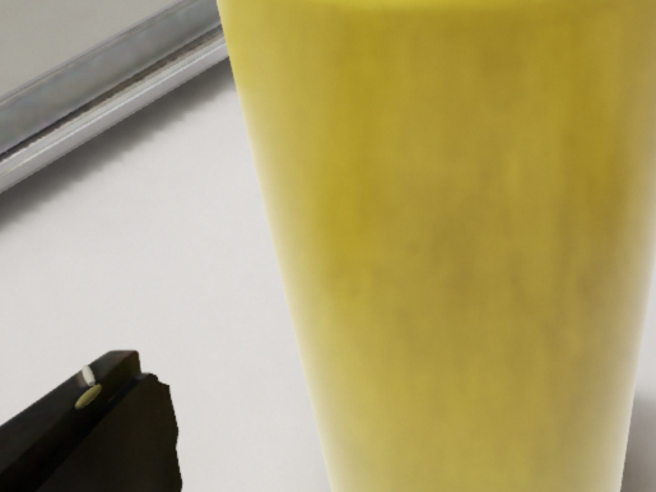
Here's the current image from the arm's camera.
What's the left-right, up-down, front-back correction to get the jaws on the spot at (278, 253)?
I can touch the spot at (278, 253) with my fingertips by moving 3.3 cm left, 1.9 cm up and 0.5 cm forward.

What's the left-right, up-down, front-back correction to get the jaws on the spot at (294, 321)?
I can touch the spot at (294, 321) with my fingertips by moving 3.3 cm left, 0.5 cm up and 1.0 cm forward.

What's the left-right, up-down, front-back correction to get the jaws on the spot at (31, 66)?
I can touch the spot at (31, 66) with my fingertips by moving 14.5 cm left, 0.8 cm up and 15.4 cm forward.

